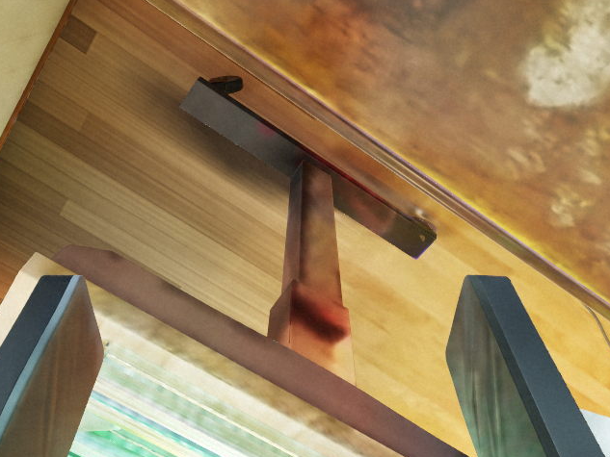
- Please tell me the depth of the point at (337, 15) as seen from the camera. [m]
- Along the camera's viewing axis, the point at (337, 15) is 0.276 metres out.
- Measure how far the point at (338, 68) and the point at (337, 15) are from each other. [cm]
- The 3D distance between the point at (338, 68) and the point at (337, 15) comes to 2.7 centimetres.
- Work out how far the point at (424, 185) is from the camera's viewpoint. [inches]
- From where the picture was taken, the point at (424, 185) is about 12.8 inches away.
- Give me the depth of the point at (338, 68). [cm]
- Along the camera's viewing axis, the point at (338, 68) is 28.9 centimetres out.
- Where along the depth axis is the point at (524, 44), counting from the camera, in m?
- The point at (524, 44) sits 0.281 metres from the camera.
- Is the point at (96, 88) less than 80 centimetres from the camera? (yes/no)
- no
